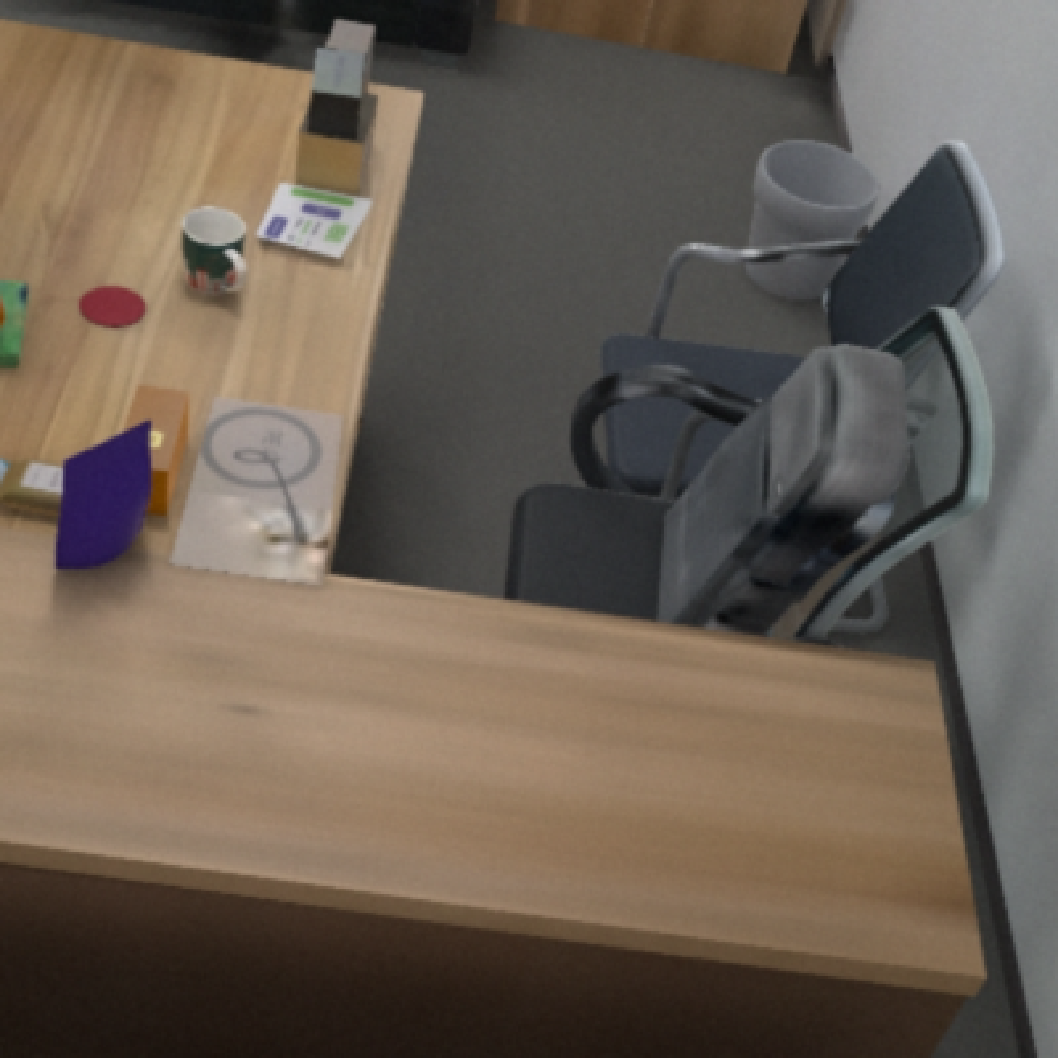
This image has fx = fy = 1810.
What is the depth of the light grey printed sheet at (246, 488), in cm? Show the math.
True size: about 18.2 cm
Edge pixels: (193, 481), (333, 501)
Size in pixels = sqrt((333 - 193)^2 + (501 - 481)^2) = 141 px
Depth = focal length * true size / size in pixels = 1810 * 18.2 / 141 = 233.6 cm
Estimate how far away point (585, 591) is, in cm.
280.1
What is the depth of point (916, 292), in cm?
308.9
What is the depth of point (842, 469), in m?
2.465
